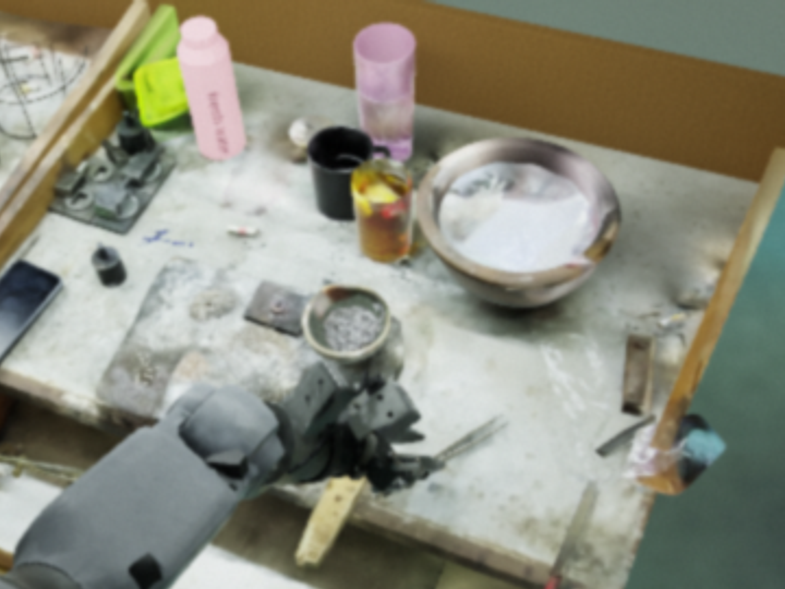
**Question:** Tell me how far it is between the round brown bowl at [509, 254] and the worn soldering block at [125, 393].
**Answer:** Roughly 0.46m

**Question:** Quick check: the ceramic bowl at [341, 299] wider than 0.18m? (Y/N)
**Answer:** N

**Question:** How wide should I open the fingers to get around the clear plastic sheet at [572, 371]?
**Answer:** Roughly 0.08m

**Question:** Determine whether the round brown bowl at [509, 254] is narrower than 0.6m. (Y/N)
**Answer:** Y

